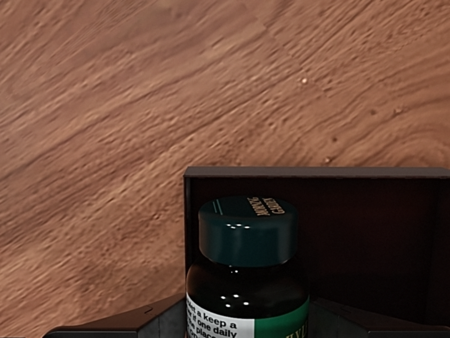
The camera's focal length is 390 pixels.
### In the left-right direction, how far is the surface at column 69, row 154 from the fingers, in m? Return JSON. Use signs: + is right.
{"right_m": -0.087}

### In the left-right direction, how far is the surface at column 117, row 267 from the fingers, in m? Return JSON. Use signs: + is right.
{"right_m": -0.066}

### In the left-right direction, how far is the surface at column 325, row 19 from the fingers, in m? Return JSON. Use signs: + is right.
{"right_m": 0.040}

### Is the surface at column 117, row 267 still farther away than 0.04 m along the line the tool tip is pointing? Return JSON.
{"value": false}

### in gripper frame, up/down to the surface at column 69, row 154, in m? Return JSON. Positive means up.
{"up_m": 0.065}

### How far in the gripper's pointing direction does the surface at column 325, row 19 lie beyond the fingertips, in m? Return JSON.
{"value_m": 0.028}

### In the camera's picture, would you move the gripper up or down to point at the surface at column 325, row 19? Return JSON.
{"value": "up"}

